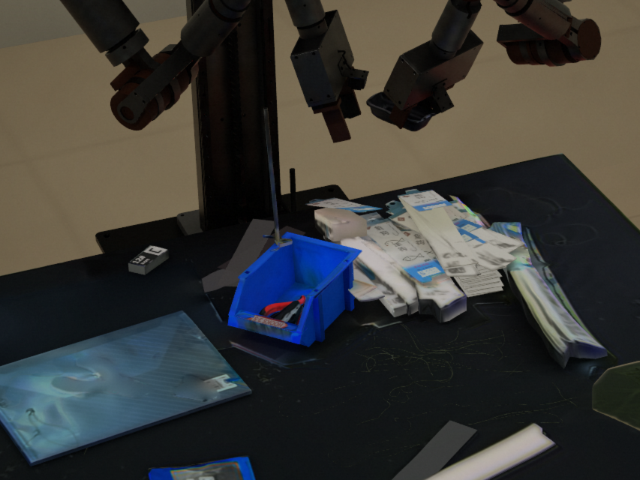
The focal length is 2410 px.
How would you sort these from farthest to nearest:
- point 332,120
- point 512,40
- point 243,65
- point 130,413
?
point 243,65, point 512,40, point 332,120, point 130,413

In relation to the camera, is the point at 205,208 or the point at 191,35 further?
the point at 205,208

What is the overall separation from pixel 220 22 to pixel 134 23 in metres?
0.147

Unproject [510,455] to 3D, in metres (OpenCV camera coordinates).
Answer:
(0.249, 0.282, 3.149)

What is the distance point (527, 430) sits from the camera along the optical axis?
3193 mm

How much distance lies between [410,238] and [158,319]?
0.402 metres

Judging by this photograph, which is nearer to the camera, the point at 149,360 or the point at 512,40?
the point at 149,360

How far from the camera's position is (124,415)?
10.653ft

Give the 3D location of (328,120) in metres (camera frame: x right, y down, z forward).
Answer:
(0.012, -0.173, 3.470)

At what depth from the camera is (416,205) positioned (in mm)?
3561

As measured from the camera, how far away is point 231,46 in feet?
13.372

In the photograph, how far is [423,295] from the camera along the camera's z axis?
11.271 ft

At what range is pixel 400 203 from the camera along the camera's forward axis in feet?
11.991

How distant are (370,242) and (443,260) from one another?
132 mm

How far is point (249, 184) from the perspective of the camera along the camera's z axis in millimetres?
4255

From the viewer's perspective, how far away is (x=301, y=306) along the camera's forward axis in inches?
135.16

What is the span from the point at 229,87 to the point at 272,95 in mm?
75

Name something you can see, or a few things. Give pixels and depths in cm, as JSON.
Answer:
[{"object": "blue plastic box", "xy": [265, 282], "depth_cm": 344.9}, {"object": "blue-grey rectangular panel", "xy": [170, 368], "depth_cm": 334.2}, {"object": "printed cards", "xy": [419, 211], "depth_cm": 351.4}]
